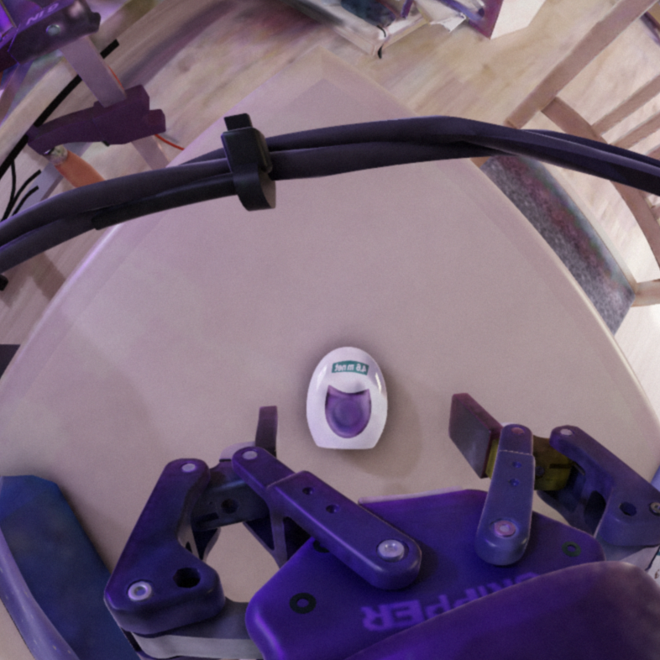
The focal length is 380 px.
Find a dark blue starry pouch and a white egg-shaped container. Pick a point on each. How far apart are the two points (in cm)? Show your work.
Dark blue starry pouch: pixel (8, 516), depth ≈ 14.7 cm
White egg-shaped container: pixel (346, 383), depth ≈ 18.0 cm
Offset across the image ≈ 19.1 cm
Depth offset = 18.0 − 14.7 = 3.3 cm
Straight-line distance = √(offset across the image² + depth offset²) = √(19.1² + 3.3²) = 19.4 cm
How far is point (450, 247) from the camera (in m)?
0.199
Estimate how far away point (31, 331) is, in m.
0.198
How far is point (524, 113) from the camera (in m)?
0.471
